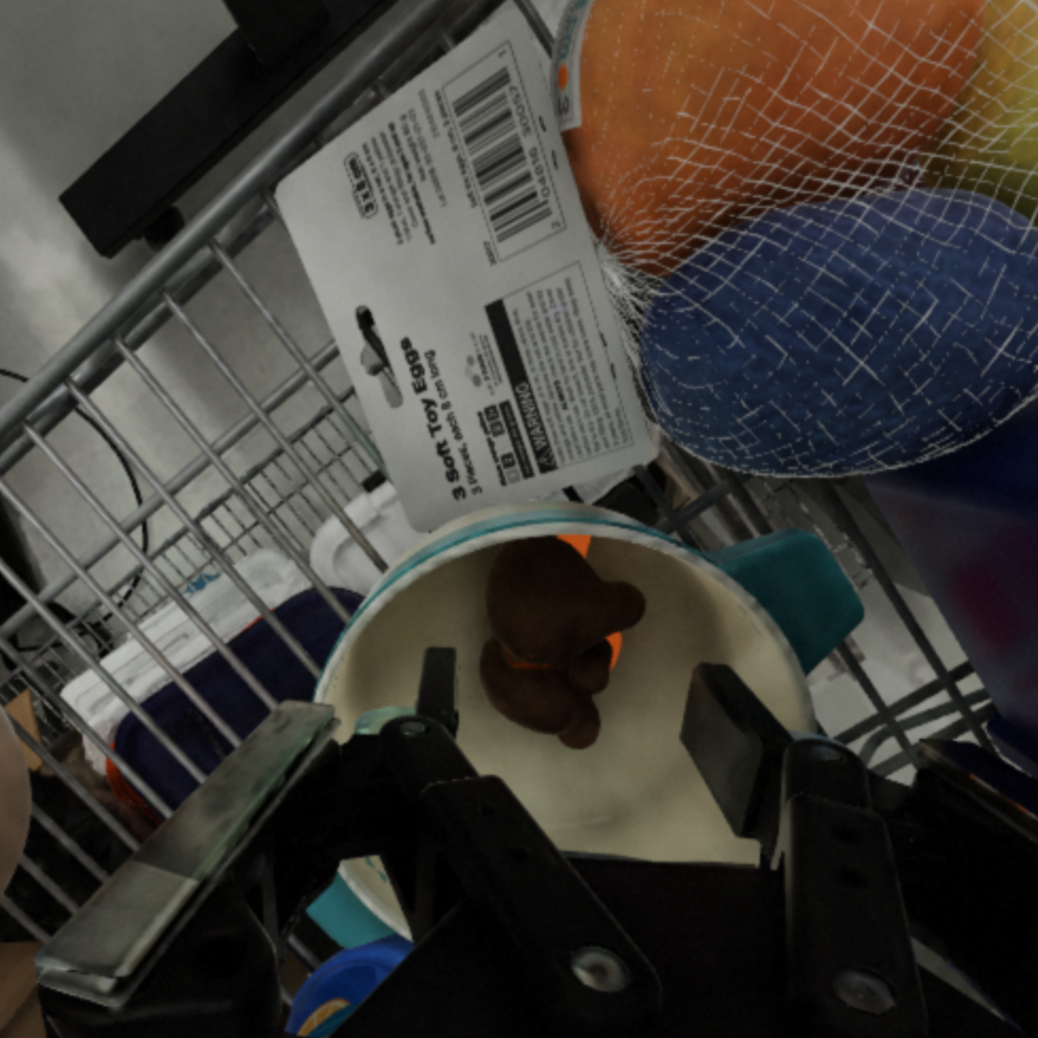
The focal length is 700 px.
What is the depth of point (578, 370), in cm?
17.1
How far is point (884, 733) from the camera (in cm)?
24.4
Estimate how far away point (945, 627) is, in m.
0.959
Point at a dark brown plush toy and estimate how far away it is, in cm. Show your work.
Pixel: (531, 616)
Opposite edges: (486, 606), (617, 656)
Apparent span = √((617 - 486)² + (656 - 606)²) = 140 px
Actual span ≈ 3.8 cm
Distance from the camera = focal length · actual span / apparent span = 700 · 3.8 / 140 = 19.0 cm
